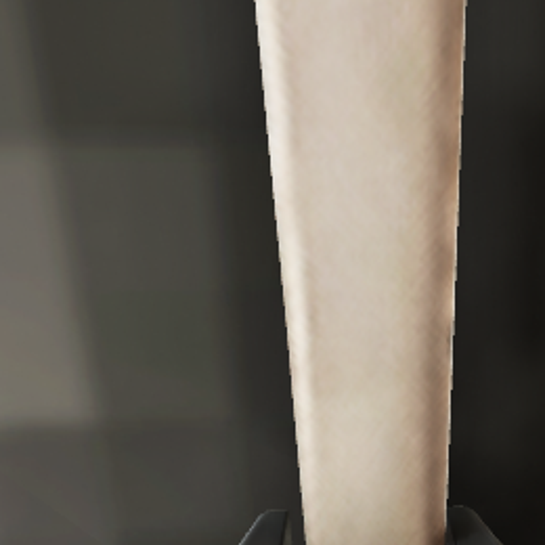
How much distance separates the camera from the point at column 401, row 112? Round it.
7 cm.
What's the distance from my viewpoint to the large serving spoon at column 369, row 518? Round it.
9 cm.
how far away is the point at column 353, row 376 from the camera in this shot
Round it.
8 cm.
From this vantage point, how far off is the point at column 416, row 202? Round it.
8 cm.
